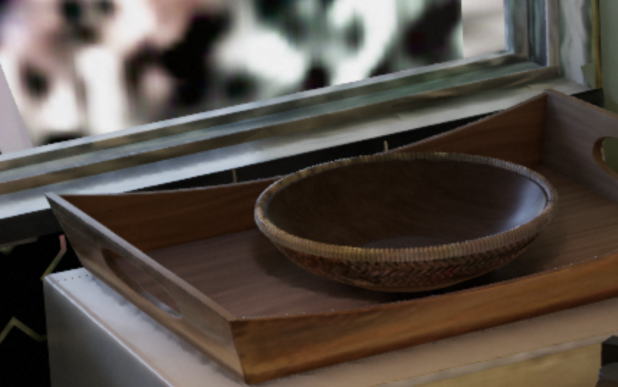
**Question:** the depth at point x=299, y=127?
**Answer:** about 2.95m

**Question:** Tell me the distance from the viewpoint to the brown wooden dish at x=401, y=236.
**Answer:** about 2.68m

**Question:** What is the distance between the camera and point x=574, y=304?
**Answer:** about 2.55m

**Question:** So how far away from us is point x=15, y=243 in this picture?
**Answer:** about 2.77m

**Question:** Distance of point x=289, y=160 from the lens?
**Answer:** about 2.87m

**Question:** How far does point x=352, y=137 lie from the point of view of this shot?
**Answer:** about 2.92m

